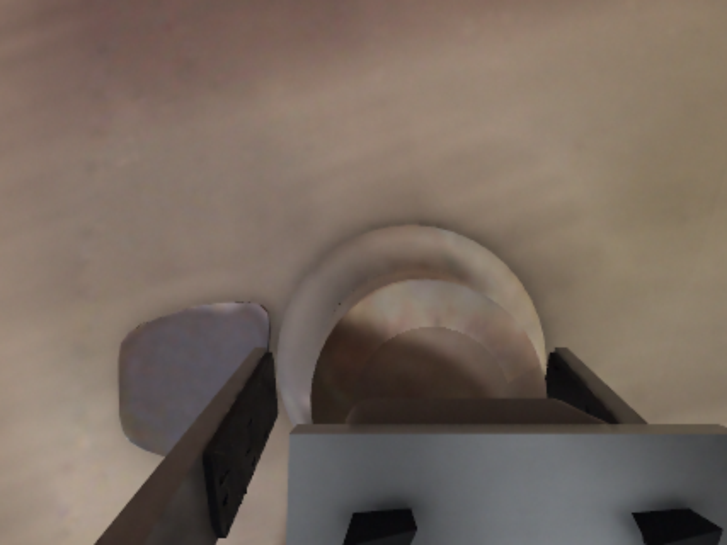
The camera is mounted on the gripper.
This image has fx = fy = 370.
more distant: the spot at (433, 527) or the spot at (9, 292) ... The spot at (9, 292).
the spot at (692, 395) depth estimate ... 16.5 cm.
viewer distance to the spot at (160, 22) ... 19.2 cm.
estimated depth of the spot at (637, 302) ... 16.9 cm.
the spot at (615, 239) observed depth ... 17.2 cm.
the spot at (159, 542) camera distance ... 6.5 cm.
